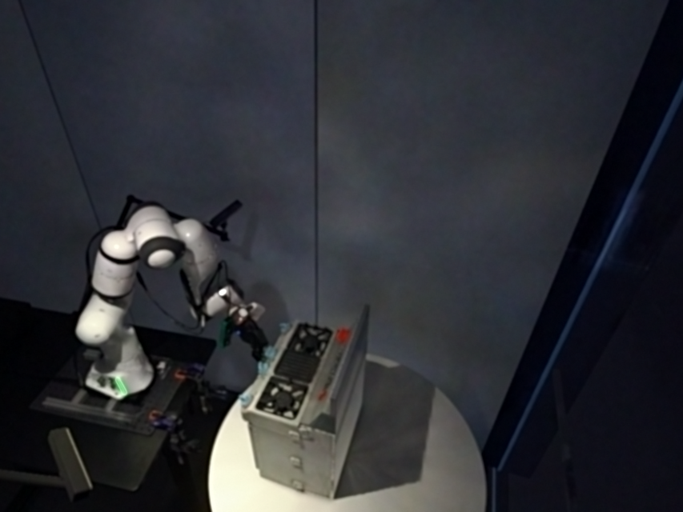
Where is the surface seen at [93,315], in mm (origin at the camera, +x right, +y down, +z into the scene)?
(-721, 174, 1285)

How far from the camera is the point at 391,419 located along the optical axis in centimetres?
165.2

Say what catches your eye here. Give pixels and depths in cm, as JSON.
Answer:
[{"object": "grey toy kitchen stove", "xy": [309, 407], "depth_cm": 125.7}]

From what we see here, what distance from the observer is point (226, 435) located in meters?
1.576

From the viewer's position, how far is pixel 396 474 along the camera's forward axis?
1.491 meters

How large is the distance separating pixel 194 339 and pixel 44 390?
1.761ft

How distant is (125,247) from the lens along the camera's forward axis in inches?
47.33

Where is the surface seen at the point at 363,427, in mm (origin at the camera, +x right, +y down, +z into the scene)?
(78, 614, 1622)

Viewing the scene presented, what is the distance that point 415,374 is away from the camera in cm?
182.0

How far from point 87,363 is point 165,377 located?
31.4 centimetres

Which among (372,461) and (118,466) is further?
(372,461)

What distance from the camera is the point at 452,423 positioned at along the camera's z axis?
164.9 cm

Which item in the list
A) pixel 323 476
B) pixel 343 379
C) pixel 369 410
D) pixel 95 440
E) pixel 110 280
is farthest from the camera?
pixel 369 410

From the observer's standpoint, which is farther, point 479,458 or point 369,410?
point 369,410

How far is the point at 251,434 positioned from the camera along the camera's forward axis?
1.317 m

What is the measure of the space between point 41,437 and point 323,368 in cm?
95.9

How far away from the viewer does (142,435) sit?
4.791 feet

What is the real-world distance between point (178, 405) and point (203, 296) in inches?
16.10
